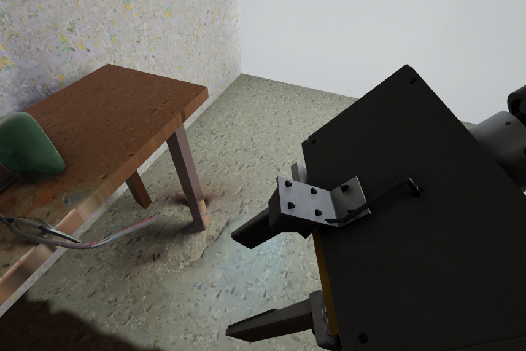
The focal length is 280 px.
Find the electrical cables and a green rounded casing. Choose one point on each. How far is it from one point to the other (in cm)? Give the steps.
Electrical cables: pixel (16, 233), depth ~ 40.5 cm
Green rounded casing: pixel (10, 131), depth ~ 47.6 cm
Difference in the image plane ~ 18.3 cm
Depth difference = 47.6 - 40.5 = 7.1 cm
Total distance = sqrt(difference in the image plane**2 + depth difference**2) = sqrt(18.3**2 + 7.1**2) = 19.6 cm
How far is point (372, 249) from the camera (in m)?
0.130
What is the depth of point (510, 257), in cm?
9.3
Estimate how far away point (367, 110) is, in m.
0.177
